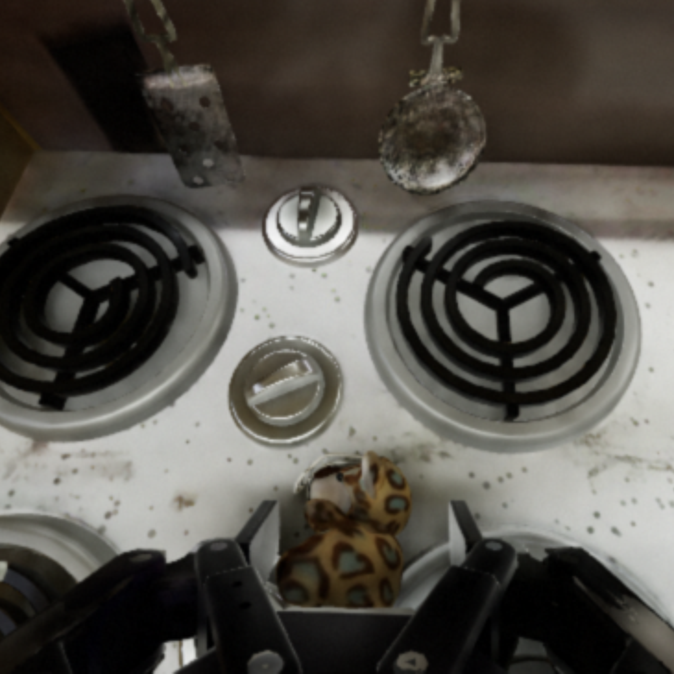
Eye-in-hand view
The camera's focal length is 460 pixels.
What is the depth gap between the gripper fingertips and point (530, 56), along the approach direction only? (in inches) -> It's 1.2 inches.
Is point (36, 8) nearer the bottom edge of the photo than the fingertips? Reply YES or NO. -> NO.
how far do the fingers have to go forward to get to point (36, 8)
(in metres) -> Roughly 0.021 metres.
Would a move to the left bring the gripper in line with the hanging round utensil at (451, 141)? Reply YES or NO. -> NO
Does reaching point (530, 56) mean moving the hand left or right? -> Point (530, 56)? right.
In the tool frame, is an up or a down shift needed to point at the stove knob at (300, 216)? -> It's up in the gripper's frame.
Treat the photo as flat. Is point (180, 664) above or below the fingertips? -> Point (180, 664) appears below the fingertips in the photo.
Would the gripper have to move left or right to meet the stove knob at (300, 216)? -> For the stove knob at (300, 216), it's left.
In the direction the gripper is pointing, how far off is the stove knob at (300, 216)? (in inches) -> Looks like 2.0 inches.
